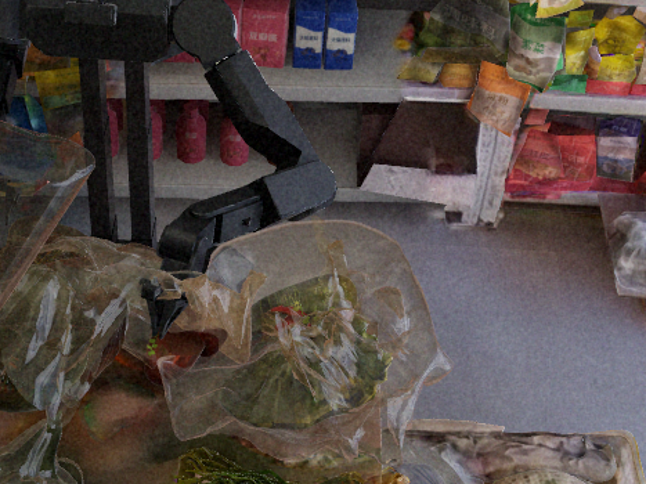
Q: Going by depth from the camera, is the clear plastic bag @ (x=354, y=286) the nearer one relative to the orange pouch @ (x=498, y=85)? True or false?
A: true
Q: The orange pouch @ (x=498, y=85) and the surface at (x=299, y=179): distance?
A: 1.20 m
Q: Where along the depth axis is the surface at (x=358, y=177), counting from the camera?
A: 3.73 m
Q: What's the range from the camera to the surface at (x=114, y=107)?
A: 3.78 m
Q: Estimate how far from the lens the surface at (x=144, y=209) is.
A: 2.83 m
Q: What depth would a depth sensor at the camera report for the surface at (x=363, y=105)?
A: 3.58 m
